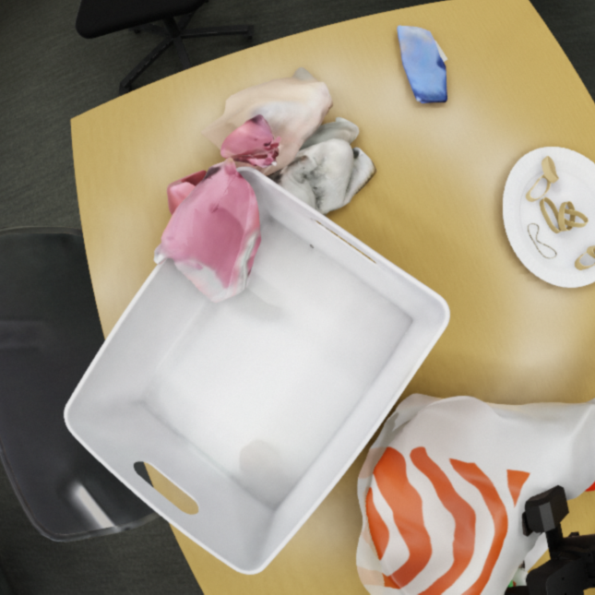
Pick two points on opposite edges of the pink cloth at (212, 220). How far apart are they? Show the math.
Actual size ≈ 19.4 cm
Endpoints: (198, 288), (231, 131)
Size in pixels = √((231 − 198)² + (288 − 131)²) = 160 px
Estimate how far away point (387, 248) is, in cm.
61.2
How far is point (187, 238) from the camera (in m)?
0.425
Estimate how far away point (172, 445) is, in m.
0.507
